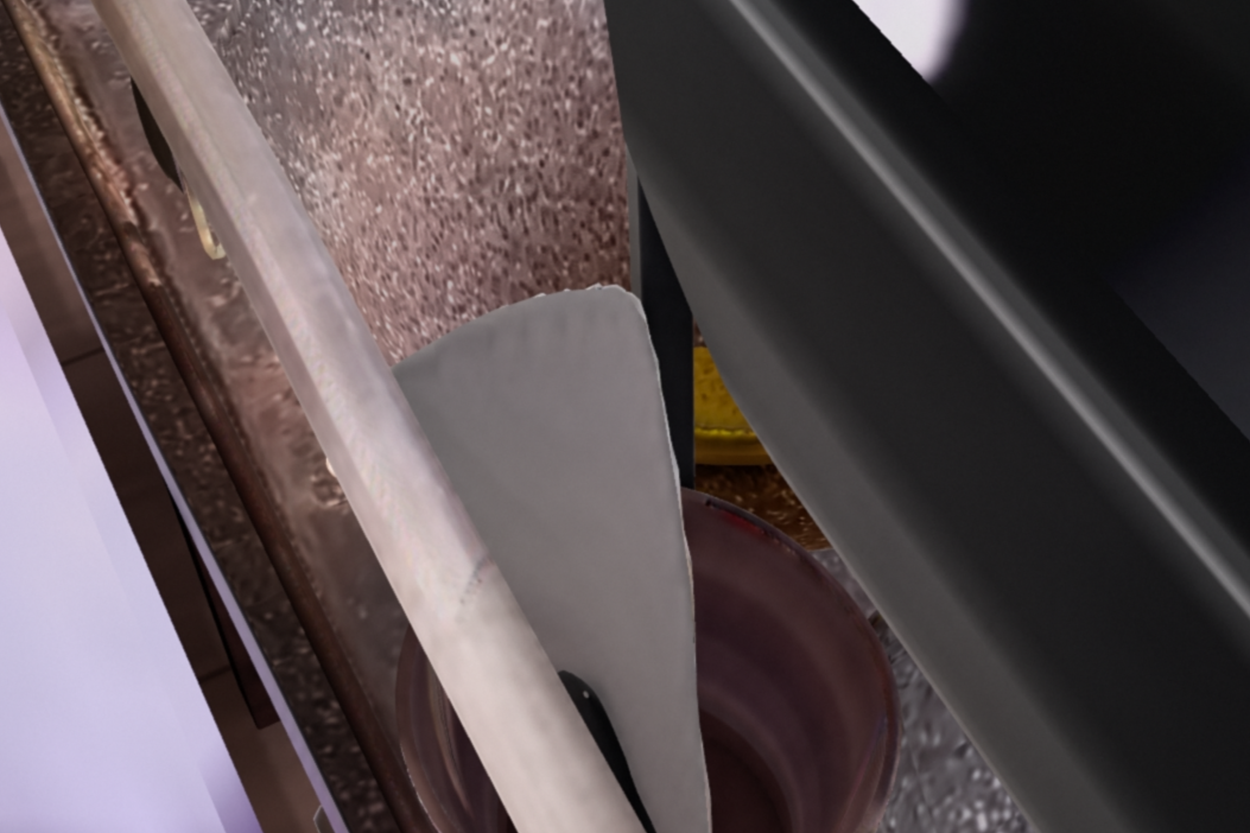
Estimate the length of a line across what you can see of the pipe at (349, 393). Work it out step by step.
Physical size ≈ 2.4 cm
Opposite edges: (307, 417), (391, 371)
Size in pixels = √((391 - 307)² + (417 - 371)²) = 96 px
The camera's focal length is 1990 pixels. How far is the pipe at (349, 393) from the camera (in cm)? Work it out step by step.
Depth = focal length · physical size / size in pixels = 1990 · 2.4 / 96 = 49.8 cm
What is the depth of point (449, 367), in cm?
56.8
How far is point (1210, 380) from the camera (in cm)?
31.0
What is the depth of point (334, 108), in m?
0.984
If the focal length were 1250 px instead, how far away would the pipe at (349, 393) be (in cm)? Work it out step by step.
Depth = focal length · physical size / size in pixels = 1250 · 2.4 / 96 = 31.2 cm
